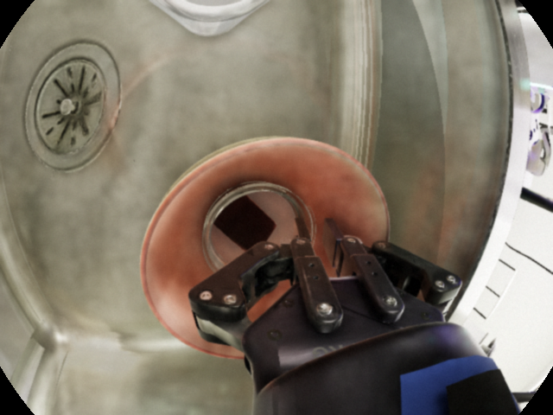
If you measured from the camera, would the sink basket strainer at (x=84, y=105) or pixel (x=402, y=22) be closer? pixel (x=402, y=22)
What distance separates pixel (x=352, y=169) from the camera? 10.9 cm
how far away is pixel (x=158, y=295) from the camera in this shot 10.2 cm
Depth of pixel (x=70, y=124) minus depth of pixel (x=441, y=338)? 9.4 cm
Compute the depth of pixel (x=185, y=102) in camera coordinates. 14.5 cm
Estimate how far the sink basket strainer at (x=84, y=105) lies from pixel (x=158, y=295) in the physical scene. 17.5 cm
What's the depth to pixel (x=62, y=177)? 12.8 cm
